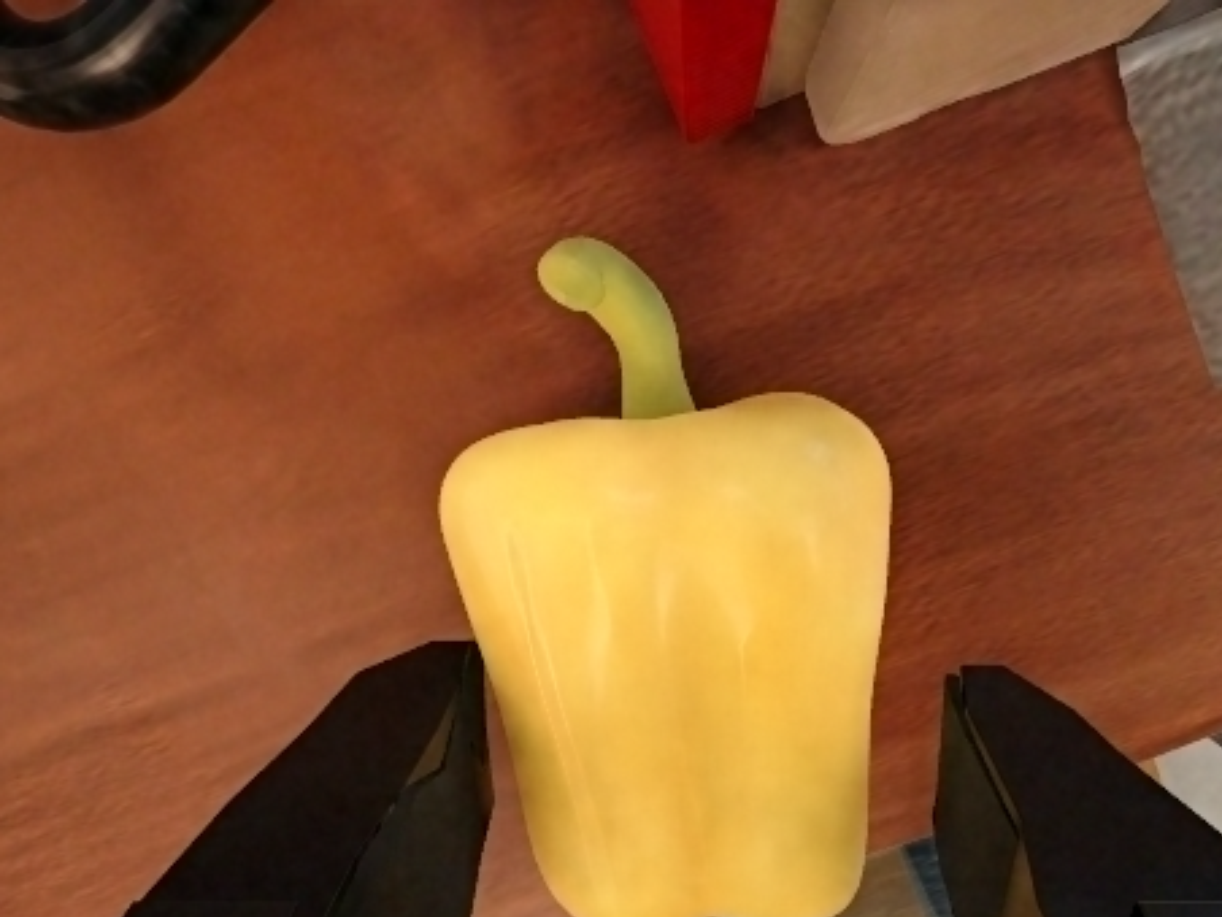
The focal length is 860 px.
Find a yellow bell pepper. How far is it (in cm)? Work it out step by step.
Position in the image: (631, 577)
Edge pixels: (457, 577), (883, 608)
Apparent span = sqrt((883 - 457)^2 + (608 - 577)^2) = 427 px
True span ≈ 4.0 cm
Depth = focal length * true span / apparent span = 860 * 4.0 / 427 = 8.1 cm
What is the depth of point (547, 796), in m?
0.086
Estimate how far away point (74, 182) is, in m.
0.111
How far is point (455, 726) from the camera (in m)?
0.084
